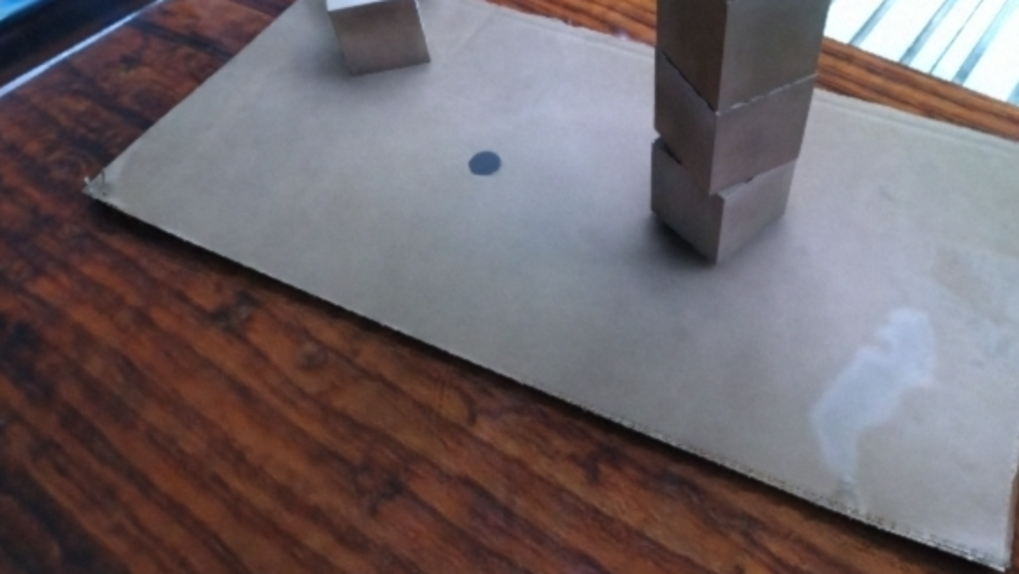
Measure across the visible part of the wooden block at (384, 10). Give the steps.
True size ≈ 5.9 cm
Edges: (331, 22), (416, 3)
Size in the image = sqrt((416 - 331)^2 + (22 - 3)^2) = 87 px
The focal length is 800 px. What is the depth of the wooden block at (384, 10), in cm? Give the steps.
Depth = focal length * true size / size in the image = 800 * 5.9 / 87 = 54.3 cm
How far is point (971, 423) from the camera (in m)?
0.408
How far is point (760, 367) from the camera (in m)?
0.434
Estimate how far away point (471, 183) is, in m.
0.522
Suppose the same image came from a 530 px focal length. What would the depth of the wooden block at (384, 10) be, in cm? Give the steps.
Depth = focal length * true size / size in the image = 530 * 5.9 / 87 = 35.9 cm
